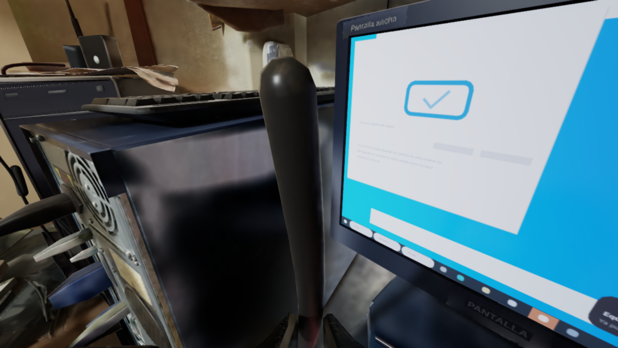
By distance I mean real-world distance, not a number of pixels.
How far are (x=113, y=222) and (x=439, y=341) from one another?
32.0cm

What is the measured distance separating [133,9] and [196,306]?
821 mm

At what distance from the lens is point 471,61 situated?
0.193 meters

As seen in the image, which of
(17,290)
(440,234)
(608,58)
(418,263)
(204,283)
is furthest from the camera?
(17,290)

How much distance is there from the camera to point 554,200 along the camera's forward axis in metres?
0.180

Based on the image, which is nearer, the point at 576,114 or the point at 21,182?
the point at 576,114

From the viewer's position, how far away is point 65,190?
0.719 feet

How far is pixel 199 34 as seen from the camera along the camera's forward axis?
708 millimetres

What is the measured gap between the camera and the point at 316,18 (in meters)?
0.672

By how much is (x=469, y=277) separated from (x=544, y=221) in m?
0.092

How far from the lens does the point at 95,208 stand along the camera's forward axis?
190mm

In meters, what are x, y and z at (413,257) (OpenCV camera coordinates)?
(0.129, 0.103, 0.284)

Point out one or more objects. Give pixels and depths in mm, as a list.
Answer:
- black keyboard [177, 112]: 190 mm
- long dark bar [293, 165]: 50 mm

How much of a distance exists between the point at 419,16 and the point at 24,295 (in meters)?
0.815

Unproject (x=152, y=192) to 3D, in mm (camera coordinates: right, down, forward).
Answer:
(-108, 13, 158)

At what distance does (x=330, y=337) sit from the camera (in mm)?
78

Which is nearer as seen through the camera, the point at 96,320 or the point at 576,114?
the point at 576,114

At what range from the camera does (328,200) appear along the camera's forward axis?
41.2 centimetres
